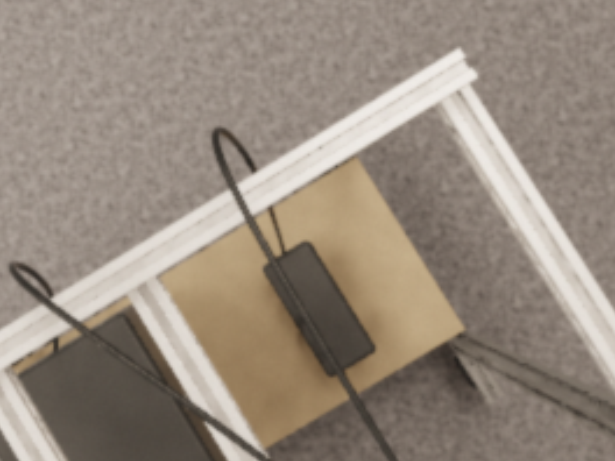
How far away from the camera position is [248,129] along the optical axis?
1192 millimetres

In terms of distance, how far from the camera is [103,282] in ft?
1.806

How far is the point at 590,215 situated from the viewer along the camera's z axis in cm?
122.1

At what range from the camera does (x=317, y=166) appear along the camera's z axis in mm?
553

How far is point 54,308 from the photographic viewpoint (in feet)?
1.645

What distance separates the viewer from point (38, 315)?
542mm

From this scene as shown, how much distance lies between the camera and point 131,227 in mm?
1182

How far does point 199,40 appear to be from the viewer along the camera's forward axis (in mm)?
1188

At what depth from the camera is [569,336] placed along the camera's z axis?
4.001 ft
